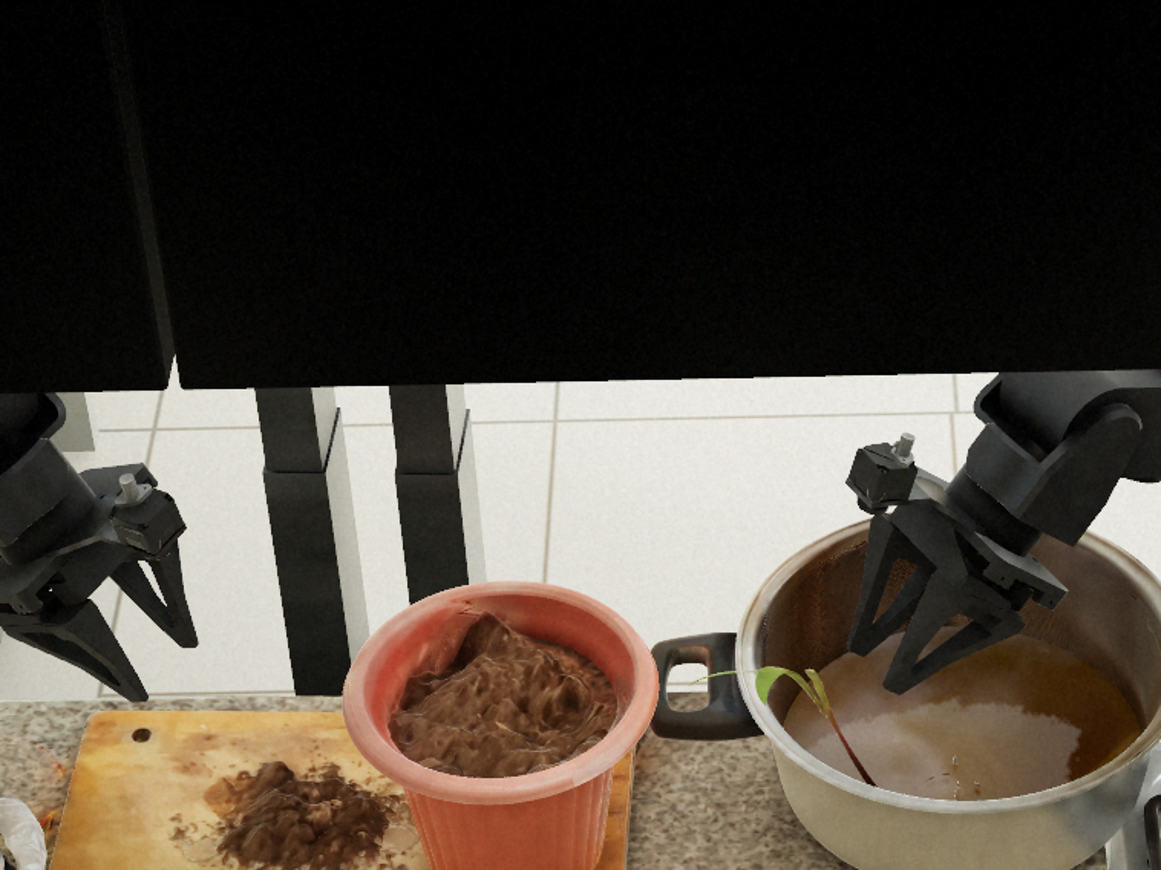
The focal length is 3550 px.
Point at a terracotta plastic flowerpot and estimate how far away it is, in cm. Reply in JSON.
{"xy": [489, 834], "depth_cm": 192.6}
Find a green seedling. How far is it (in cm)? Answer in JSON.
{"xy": [765, 674], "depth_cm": 187.4}
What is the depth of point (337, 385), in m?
1.195
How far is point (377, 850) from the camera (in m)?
2.015
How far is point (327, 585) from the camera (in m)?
2.579
